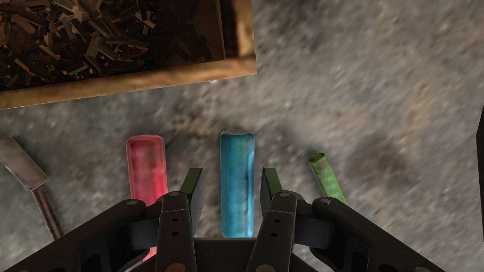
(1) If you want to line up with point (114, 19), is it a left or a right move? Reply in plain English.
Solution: Left, that's it.
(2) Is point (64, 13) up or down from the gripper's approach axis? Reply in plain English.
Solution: In the gripper frame, pointing straight at point (64, 13) requires the gripper to move up.
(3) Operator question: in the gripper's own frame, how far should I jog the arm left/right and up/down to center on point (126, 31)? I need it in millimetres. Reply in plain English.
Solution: Shift 64 mm to the left and 96 mm up.
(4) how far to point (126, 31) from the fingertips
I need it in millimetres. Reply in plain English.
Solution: 116 mm.
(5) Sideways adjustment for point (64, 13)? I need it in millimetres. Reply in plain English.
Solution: Looks like 100 mm to the left.
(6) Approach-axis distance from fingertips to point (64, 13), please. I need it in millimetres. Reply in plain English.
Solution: 6 mm.
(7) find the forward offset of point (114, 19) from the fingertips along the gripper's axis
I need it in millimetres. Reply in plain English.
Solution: That'd be 6 mm.
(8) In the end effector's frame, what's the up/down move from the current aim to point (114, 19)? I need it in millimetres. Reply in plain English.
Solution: Approximately 103 mm up.
